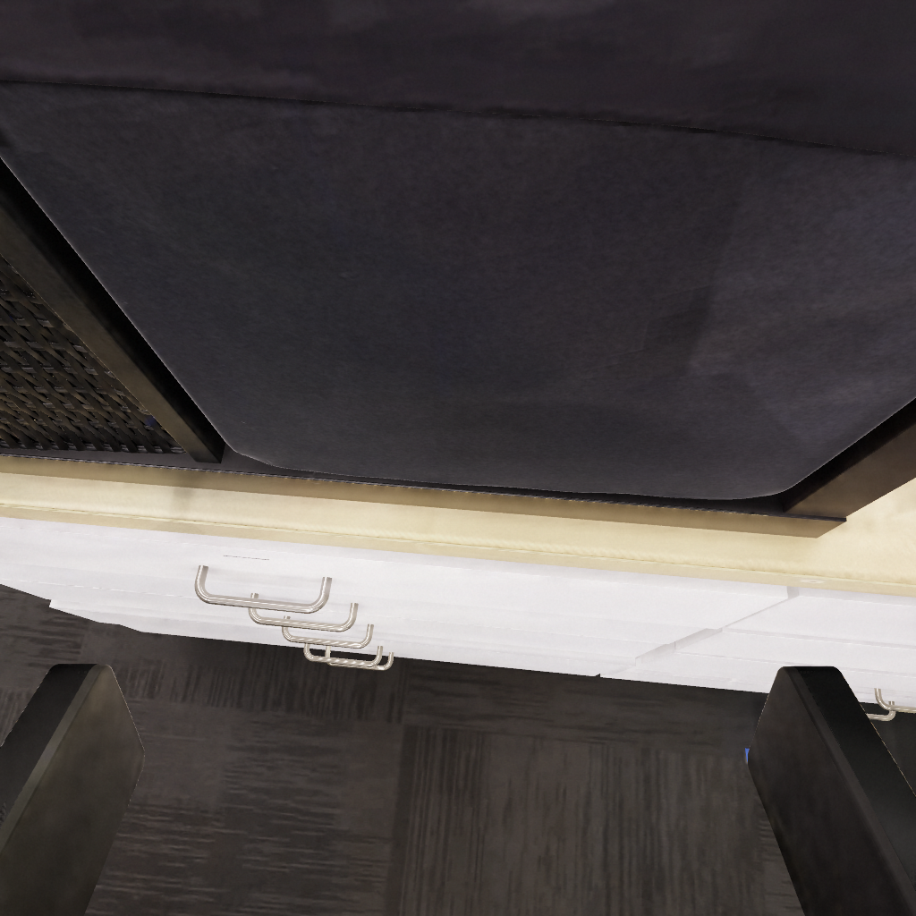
Q1. Before grasping the surface at (92, 452), should you move the gripper right? Write 1 for yes and 0 for no.
A1. 0

Q2. For this frame, decide whether the end effector is aligned with the surface at (731, 79) to within 1.8 inches. Write 1 for yes and 0 for no.
A2. 0

Q3. At what distance from the camera does the surface at (667, 26) appear? In inches, please. Round it. Answer in a sentence.
A3. The surface at (667, 26) has a depth from the camera of 6 inches.

